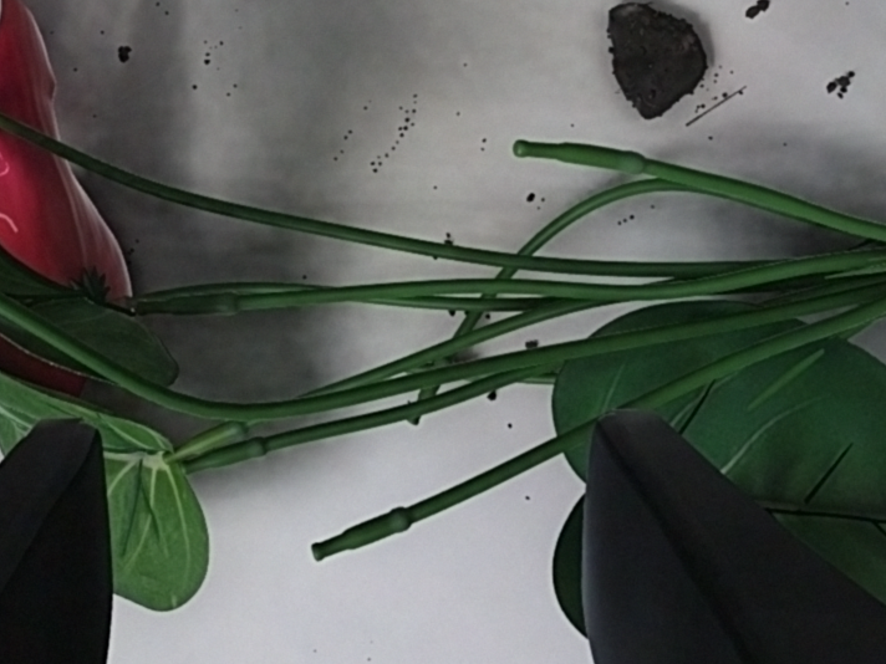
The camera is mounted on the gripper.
**How far do the fingertips need to slide left or right to match up with the point at (421, 32), in centimetres?**
Roughly 2.2cm to the right.

**In the direction the gripper is pointing, how far off is the green plant at (27, 277), in centimetres?**
Close to 12.1cm.

**depth of the point at (421, 32)
(Unit: centimetres)**
About 31.5cm.

**Please report the distance between the lens and the point at (656, 307). (Unit: centimetres)**
Estimated at 24.9cm.

